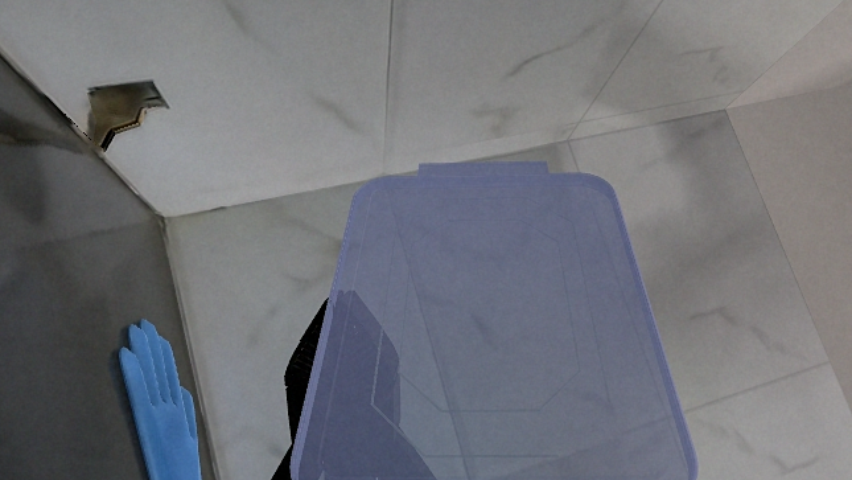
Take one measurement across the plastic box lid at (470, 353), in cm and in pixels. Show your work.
Actual size ≈ 14.5 cm
Edges: (316, 353), (665, 353)
Size in pixels = 665 - 316 = 349 px
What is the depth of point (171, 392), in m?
0.546
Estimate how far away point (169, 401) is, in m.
0.525
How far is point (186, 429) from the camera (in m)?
0.553
